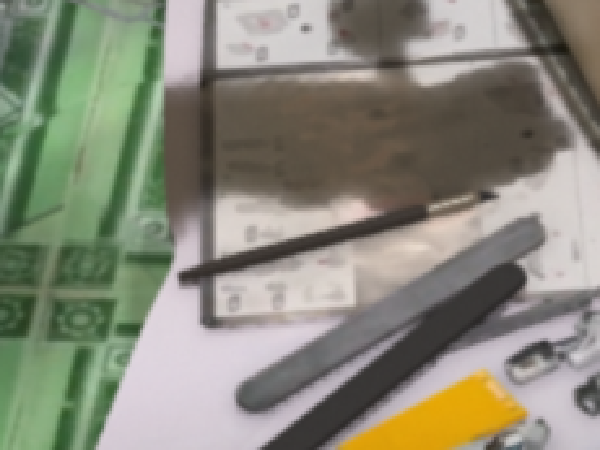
The long black sanding stick at [287, 443] and pixel [328, 433] sit about 2 cm from each other.
Pixel [450, 404] has a depth from the camera of 186 cm.
The black hobby knife at [279, 251] is at a depth of 194 cm.
The picture puts pixel [393, 146] at a depth of 200 cm.
Going straight from the gray sanding stick at [510, 245] to the black hobby knife at [279, 251] covers 11 cm.
In this image, the depth of the long black sanding stick at [287, 443] is roughly 185 cm.
